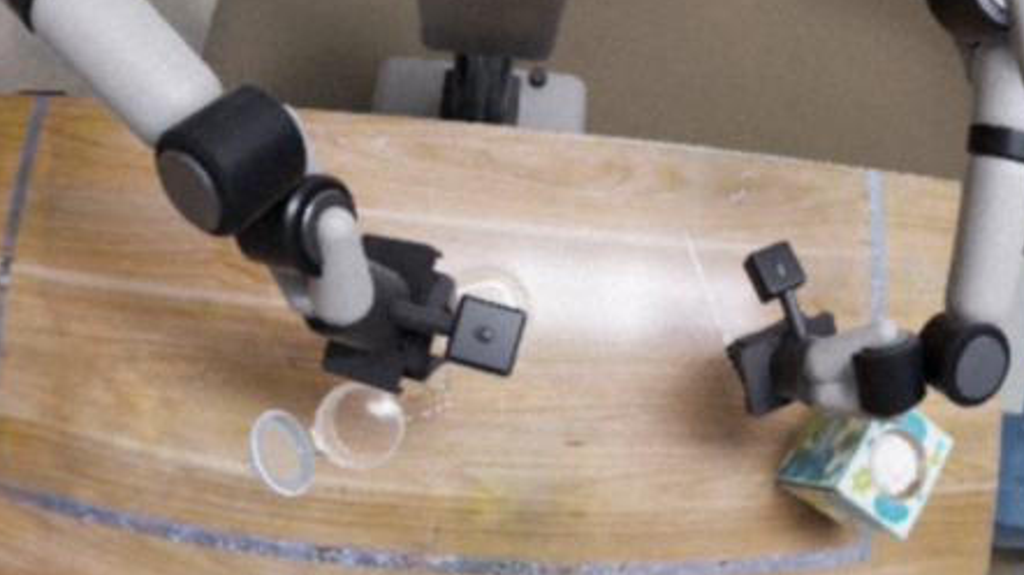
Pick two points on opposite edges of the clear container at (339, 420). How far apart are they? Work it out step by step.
Real size ≈ 7.6 cm
Edges: (329, 391), (358, 470)
Apparent size = √((358 - 329)² + (470 - 391)²) = 84 px
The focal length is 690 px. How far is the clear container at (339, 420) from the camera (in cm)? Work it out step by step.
Distance from the camera = focal length × real size / apparent size = 690 × 7.6 / 84 = 62.4 cm
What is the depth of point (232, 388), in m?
0.680
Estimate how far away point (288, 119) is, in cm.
34.1
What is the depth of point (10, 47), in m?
0.943
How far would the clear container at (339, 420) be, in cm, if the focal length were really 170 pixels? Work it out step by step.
Distance from the camera = focal length × real size / apparent size = 170 × 7.6 / 84 = 15.4 cm
